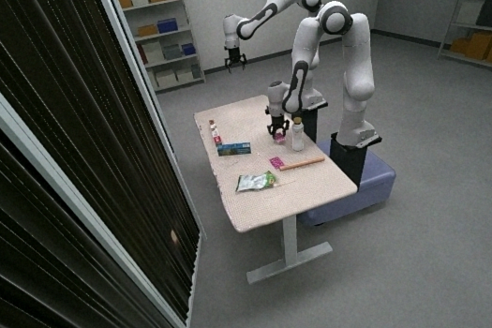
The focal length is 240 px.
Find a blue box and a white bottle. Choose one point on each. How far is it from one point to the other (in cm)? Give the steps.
Blue box: pixel (221, 152), depth ≈ 140.9 cm
White bottle: pixel (297, 134), depth ≈ 128.8 cm
Gap across the image ≈ 42.8 cm
Depth gap = 140.9 - 128.8 = 12.1 cm
Total distance = sqrt(gap across the image^2 + depth gap^2) = sqrt(42.8^2 + 12.1^2) = 44.5 cm
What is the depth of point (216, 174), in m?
1.308
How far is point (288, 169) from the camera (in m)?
1.246
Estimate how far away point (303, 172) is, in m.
1.224
